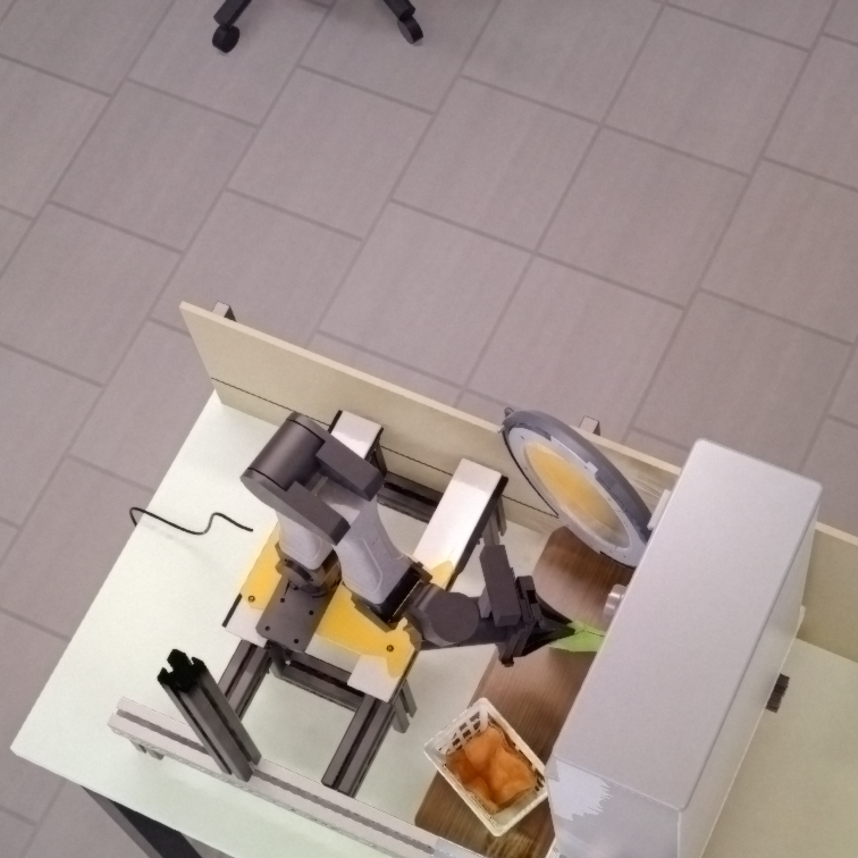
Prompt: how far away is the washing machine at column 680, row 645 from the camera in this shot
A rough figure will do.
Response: It's 2.1 metres away.

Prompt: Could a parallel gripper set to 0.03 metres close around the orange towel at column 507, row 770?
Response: No

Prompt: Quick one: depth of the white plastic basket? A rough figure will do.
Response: Looks like 2.5 metres.

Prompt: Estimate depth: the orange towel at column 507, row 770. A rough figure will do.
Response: I'd estimate 2.5 metres.

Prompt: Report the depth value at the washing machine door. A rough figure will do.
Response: Approximately 2.4 metres.

